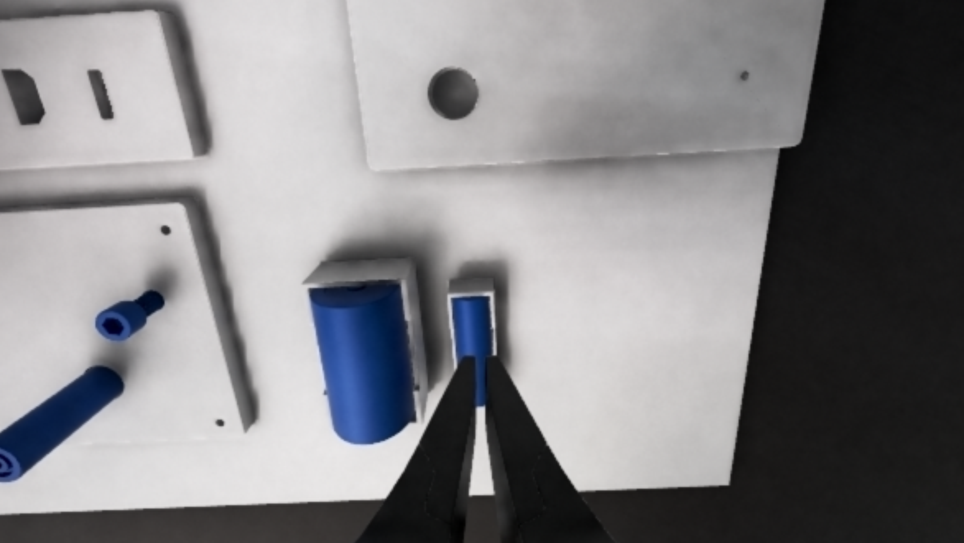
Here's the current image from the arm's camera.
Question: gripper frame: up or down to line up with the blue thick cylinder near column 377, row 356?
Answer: down

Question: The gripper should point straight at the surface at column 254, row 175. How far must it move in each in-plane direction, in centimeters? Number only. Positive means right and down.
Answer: (-8.7, -4.0)

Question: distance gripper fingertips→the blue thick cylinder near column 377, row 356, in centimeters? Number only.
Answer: 4.1

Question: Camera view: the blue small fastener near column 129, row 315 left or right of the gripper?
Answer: left

